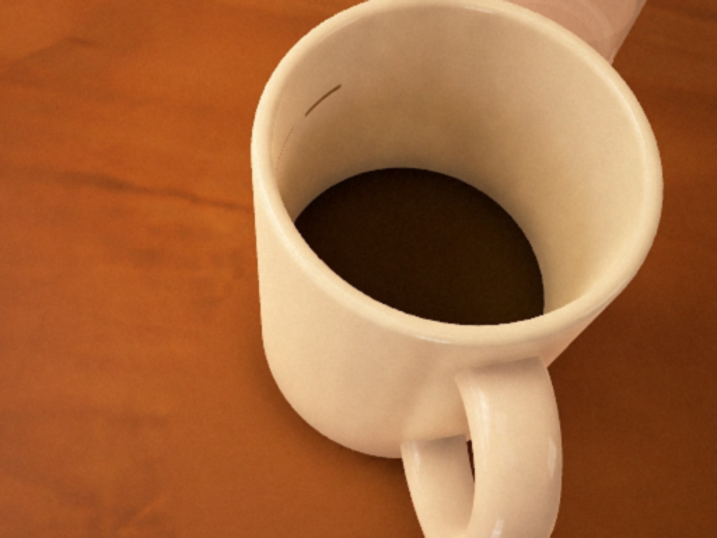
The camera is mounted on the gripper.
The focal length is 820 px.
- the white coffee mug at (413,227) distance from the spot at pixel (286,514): 8.6cm
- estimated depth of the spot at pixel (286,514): 22.4cm
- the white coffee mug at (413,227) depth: 22.6cm
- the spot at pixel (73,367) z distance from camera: 23.6cm
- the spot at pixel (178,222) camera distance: 25.9cm
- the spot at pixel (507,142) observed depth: 21.0cm
